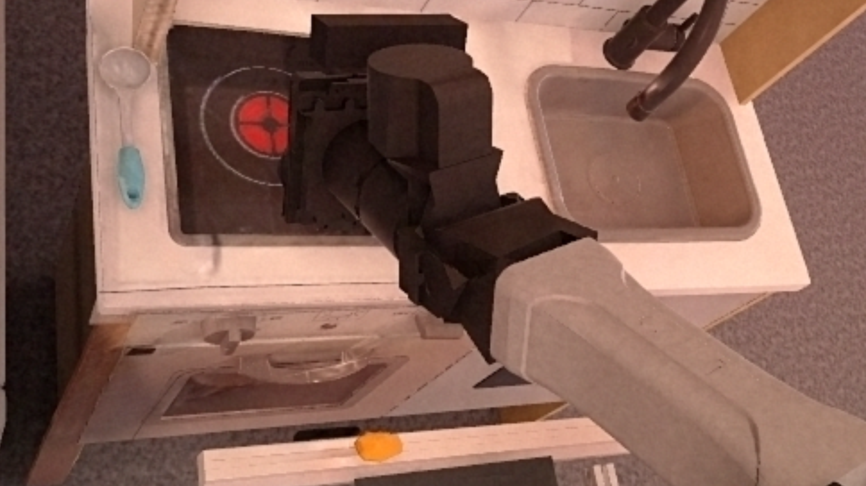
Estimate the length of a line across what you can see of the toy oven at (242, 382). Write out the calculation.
True span ≈ 33.5 cm
Edges: (98, 395), (452, 364)
Apparent span = sqrt((452 - 98)^2 + (395 - 364)^2) = 355 px
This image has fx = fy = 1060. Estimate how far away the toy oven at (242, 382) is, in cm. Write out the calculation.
Distance = focal length * true span / apparent span = 1060 * 33.5 / 355 = 100.0 cm
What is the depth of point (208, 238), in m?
0.778
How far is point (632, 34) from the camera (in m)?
1.016
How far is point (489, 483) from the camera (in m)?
0.784
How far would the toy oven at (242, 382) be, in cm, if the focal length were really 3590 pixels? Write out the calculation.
Distance = focal length * true span / apparent span = 3590 * 33.5 / 355 = 338.8 cm
